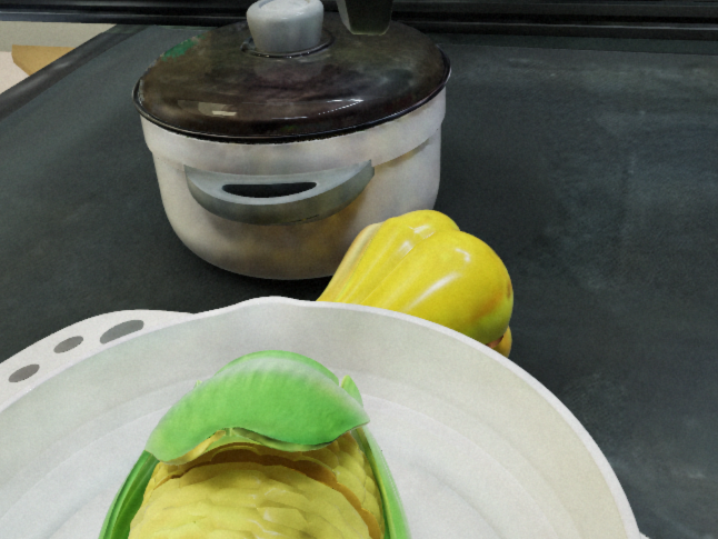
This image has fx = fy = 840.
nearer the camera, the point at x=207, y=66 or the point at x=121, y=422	The point at x=121, y=422
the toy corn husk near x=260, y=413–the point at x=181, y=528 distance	0.019 m
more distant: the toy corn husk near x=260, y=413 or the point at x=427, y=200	The point at x=427, y=200
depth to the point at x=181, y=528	0.109 m
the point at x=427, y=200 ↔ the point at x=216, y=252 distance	0.077 m
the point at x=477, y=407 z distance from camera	0.162 m
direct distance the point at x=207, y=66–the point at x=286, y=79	0.033 m
